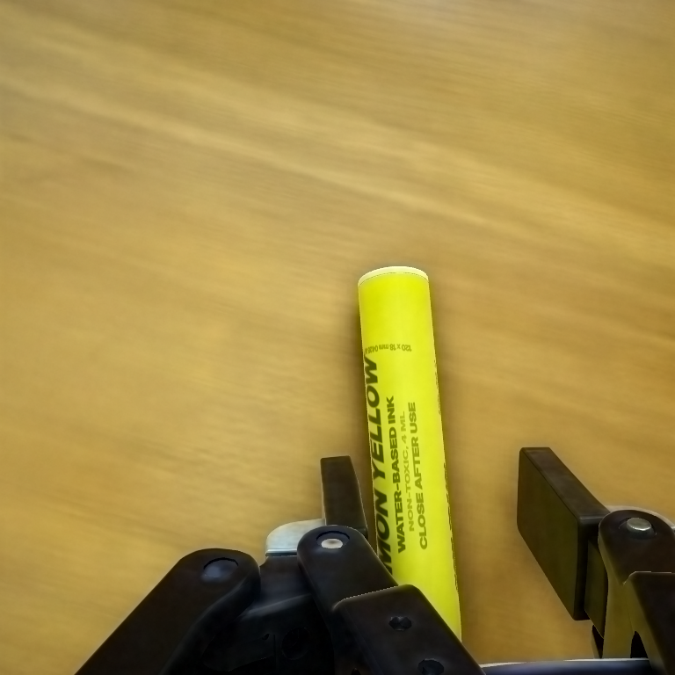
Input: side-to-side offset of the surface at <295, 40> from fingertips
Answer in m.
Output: For the surface at <295, 40>: 0.030 m to the left.
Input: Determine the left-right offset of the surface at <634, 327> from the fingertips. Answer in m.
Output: 0.062 m to the right, more or less.
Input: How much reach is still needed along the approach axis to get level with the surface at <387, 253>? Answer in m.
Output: Roughly 0.042 m.
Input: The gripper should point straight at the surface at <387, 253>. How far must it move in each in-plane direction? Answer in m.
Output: Approximately 0.006 m to the left and 0.051 m up.
